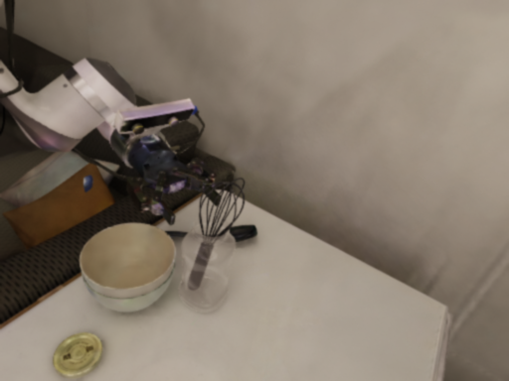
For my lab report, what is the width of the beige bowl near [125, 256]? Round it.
About 6 inches
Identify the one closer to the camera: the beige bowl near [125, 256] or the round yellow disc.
The round yellow disc
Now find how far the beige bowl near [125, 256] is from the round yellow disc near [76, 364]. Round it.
About 7 inches
